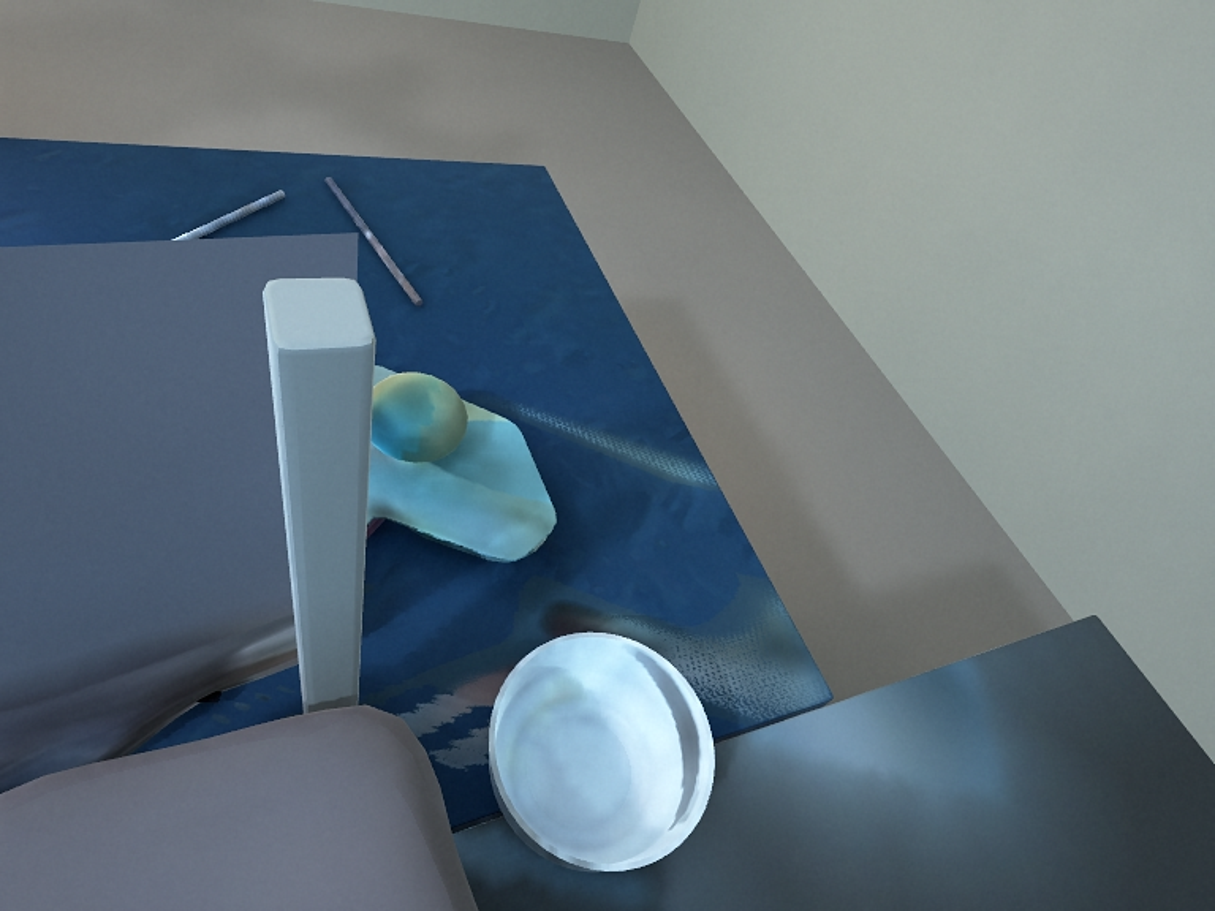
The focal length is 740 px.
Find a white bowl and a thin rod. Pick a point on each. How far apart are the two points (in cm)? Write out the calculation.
White bowl: pixel (575, 771), depth ≈ 44.1 cm
Thin rod: pixel (377, 249), depth ≈ 69.2 cm
Gap in the image plane ≈ 42.9 cm
Depth gap = 69.2 - 44.1 = 25.1 cm
Distance = √(gap in the image plane² + depth gap²) = √(42.9² + 25.1²) = 49.7 cm
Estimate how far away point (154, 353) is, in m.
0.199
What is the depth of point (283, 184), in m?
0.724
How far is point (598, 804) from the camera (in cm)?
43.3
